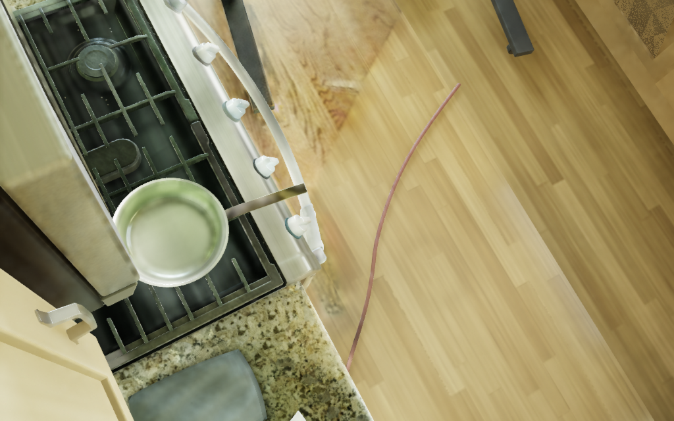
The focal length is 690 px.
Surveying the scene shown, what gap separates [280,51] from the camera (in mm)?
2532

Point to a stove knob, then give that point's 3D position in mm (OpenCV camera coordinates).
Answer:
[264,167], at (-146, -87, 1398)

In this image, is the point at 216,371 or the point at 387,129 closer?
the point at 216,371

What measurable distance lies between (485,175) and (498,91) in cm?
35.5

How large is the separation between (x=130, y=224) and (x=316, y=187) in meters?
1.15

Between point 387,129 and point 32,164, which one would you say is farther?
point 387,129

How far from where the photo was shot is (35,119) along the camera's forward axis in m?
0.43

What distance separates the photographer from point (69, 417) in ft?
1.58

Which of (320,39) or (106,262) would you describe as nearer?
(106,262)

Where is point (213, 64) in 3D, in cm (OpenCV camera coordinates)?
(-44.3, -52.6, 247.5)

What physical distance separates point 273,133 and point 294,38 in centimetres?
112.4

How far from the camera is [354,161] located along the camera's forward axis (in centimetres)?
244.4

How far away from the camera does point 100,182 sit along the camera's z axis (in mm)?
1319

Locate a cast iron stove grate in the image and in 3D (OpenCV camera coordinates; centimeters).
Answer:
(199, 319), at (-25.6, 20.2, 127.9)

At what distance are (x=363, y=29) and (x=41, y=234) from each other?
7.271 ft

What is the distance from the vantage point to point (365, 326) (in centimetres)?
227.1

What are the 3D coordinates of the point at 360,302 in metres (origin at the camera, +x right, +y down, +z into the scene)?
(0.078, 0.308, 2.293)

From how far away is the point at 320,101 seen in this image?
98.23 inches

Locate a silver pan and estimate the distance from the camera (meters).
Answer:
(153,215), 1.312 meters

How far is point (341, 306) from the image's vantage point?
227.9 centimetres
